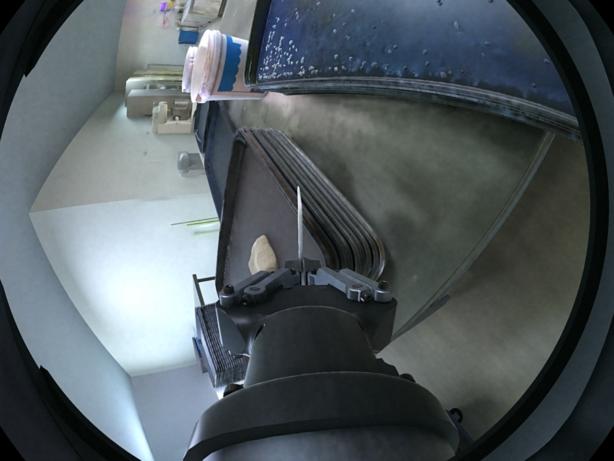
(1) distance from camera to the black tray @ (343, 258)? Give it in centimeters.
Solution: Roughly 28.6 cm.
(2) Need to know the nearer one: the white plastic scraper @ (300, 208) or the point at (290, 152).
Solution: The white plastic scraper @ (300, 208).
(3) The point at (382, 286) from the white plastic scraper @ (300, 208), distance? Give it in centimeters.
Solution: Roughly 11.1 cm.
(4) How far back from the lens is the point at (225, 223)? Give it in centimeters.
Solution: Roughly 66.1 cm.
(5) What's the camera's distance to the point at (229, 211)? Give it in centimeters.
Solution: Roughly 63.5 cm.
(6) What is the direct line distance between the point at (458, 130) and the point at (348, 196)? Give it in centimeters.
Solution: Roughly 20.9 cm.
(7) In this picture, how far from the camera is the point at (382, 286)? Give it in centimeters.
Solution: Roughly 11.7 cm.
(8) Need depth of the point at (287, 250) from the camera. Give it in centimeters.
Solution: Roughly 40.9 cm.
